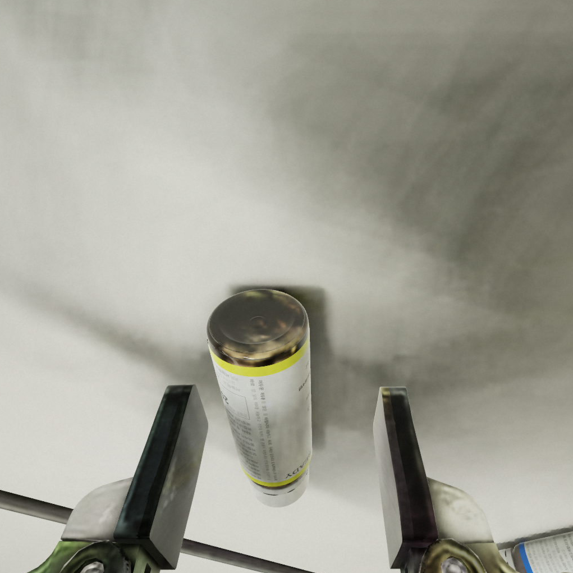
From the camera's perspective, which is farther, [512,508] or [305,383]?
[512,508]

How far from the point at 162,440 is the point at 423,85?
0.303ft

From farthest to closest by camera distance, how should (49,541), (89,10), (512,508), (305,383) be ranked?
(49,541) > (512,508) > (305,383) > (89,10)

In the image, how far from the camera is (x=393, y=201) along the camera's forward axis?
0.08 meters

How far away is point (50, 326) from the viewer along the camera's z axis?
112 millimetres

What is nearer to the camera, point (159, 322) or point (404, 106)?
point (404, 106)

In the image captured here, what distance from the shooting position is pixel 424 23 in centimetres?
6.4

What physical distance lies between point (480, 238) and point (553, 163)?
2.0 cm

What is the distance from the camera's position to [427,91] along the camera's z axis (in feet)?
0.23

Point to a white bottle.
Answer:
[279,375]

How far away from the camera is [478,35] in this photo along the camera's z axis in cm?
6.4

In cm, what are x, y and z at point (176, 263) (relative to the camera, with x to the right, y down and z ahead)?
(-2.6, -0.5, 9.6)

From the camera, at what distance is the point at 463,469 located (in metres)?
0.15

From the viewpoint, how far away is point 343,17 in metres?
0.07

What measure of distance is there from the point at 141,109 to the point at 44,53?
0.054 ft

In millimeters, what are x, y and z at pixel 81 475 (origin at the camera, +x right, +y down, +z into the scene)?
(-87, 80, 166)

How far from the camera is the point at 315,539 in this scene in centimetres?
20.2

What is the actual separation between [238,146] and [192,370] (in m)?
0.07
